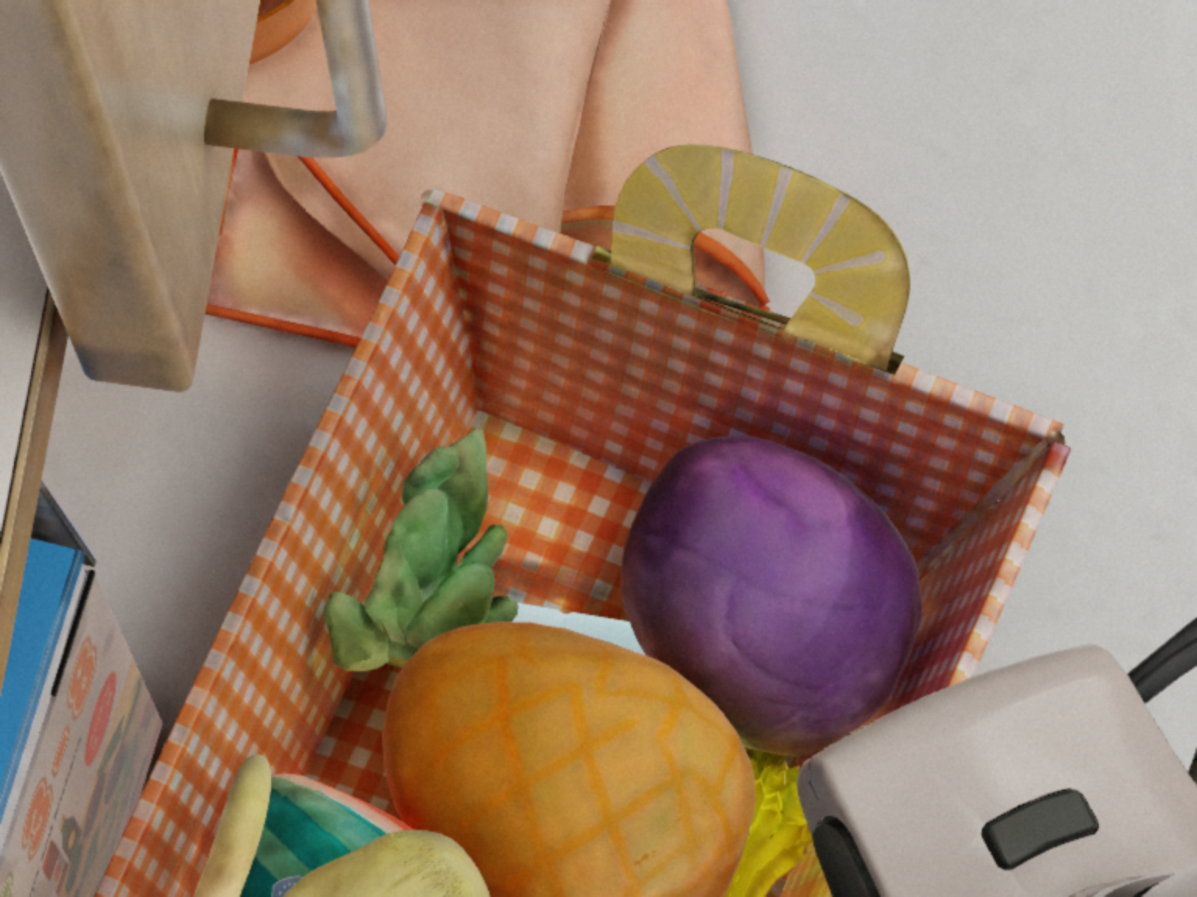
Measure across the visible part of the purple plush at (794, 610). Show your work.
Actual span ≈ 8.5 cm
Edges: (654, 479), (888, 698)
Apparent span = √((888 - 654)² + (698 - 479)²) = 320 px
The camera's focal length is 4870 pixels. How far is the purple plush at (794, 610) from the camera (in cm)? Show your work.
Depth = focal length · actual span / apparent span = 4870 · 8.5 / 320 = 129.4 cm
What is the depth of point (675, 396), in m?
1.31
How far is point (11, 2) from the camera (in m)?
0.67
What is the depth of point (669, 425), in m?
1.32
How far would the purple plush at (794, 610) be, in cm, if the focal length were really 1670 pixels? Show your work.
Depth = focal length · actual span / apparent span = 1670 · 8.5 / 320 = 44.4 cm
